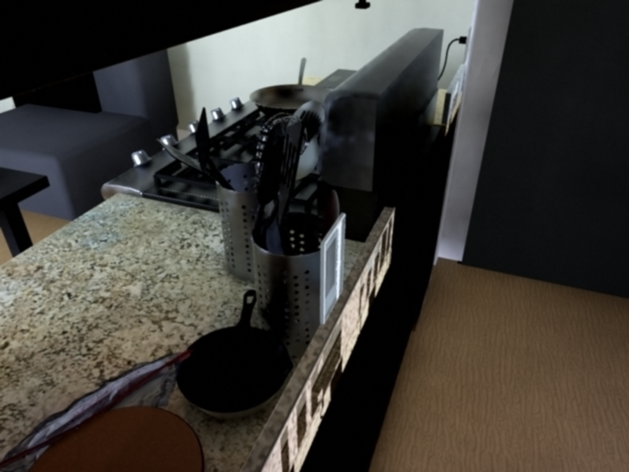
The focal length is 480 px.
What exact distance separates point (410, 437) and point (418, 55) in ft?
3.952

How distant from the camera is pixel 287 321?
660mm

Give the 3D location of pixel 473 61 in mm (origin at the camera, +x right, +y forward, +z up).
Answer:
(656, 1977, 720)

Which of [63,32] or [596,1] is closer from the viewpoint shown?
[63,32]

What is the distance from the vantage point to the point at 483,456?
5.066 feet

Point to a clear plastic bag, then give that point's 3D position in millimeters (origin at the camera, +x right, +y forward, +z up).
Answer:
[140,391], at (-190, 524, -170)

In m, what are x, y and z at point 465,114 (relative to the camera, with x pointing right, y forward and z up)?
(0.660, 2.093, 0.533)

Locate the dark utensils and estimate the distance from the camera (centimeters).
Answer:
[296, 130], 55.5 centimeters

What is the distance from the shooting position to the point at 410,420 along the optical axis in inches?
65.26

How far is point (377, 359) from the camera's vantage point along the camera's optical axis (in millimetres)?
1074

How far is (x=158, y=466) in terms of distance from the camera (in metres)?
0.443

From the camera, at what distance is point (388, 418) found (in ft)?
5.466

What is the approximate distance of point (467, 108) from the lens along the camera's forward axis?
6.817 ft

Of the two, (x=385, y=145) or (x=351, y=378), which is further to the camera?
(x=385, y=145)

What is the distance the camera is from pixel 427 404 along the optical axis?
5.623ft

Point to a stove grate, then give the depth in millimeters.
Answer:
(166, 169), 1150 millimeters

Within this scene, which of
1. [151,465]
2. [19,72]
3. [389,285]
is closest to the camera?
[19,72]

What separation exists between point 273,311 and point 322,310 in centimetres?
12.7

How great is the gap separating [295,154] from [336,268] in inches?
5.83

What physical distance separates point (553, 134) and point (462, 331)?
0.903m
